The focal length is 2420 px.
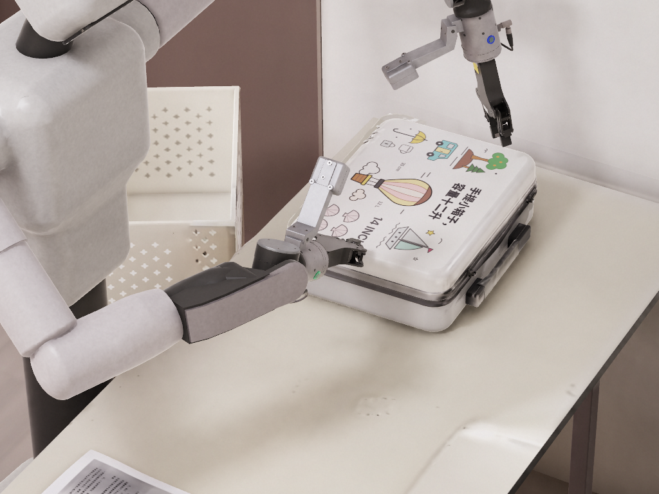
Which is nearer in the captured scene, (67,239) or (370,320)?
(67,239)

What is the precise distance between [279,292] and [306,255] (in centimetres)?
11.2

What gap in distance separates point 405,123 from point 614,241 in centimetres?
37.3

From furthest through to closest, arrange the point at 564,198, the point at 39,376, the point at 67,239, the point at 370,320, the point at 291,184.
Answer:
1. the point at 291,184
2. the point at 564,198
3. the point at 370,320
4. the point at 67,239
5. the point at 39,376

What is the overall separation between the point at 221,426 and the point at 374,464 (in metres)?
0.227

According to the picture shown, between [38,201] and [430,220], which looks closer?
[38,201]

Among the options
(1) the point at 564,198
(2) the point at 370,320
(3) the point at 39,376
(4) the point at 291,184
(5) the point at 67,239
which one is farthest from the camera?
(4) the point at 291,184

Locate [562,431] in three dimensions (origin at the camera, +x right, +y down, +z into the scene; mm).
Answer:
(405, 321, 4204)

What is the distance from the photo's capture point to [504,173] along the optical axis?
365.7 centimetres

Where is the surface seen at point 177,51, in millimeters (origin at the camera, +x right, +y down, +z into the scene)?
(-285, -368, 4541)

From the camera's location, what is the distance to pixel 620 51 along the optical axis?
3705 mm

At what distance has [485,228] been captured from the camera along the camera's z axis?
355.8cm

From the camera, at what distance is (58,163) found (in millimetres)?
3166

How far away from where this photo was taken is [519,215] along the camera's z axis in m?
3.668

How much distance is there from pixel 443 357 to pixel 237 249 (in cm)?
53.8

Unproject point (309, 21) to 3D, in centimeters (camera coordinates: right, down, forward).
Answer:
(-3.6, -40.4, 433.4)

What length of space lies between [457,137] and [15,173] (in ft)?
2.752

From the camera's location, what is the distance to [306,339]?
352.2 centimetres

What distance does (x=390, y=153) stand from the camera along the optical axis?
12.153ft

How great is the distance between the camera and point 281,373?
3.461 meters

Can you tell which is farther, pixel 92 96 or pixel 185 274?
pixel 185 274

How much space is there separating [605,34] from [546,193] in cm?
27.7

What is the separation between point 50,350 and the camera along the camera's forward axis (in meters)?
3.043
